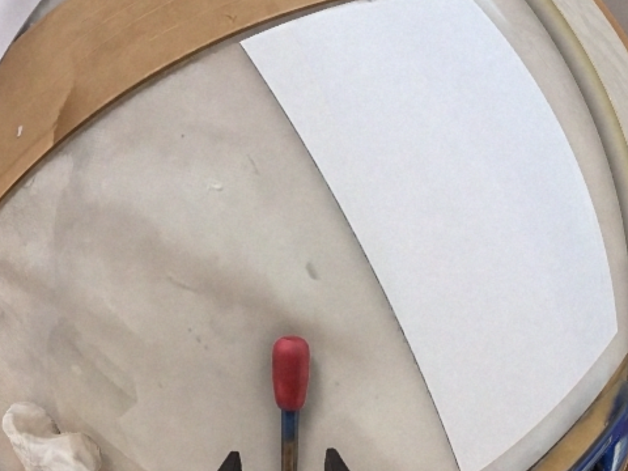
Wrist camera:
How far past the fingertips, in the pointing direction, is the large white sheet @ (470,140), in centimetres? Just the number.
5.8

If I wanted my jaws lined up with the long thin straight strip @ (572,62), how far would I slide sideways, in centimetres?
right 21.8

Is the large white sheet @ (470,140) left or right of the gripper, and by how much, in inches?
right 3.6

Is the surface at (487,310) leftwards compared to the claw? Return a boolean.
false

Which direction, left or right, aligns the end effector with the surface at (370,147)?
right

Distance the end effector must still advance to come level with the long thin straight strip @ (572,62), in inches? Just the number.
3.3

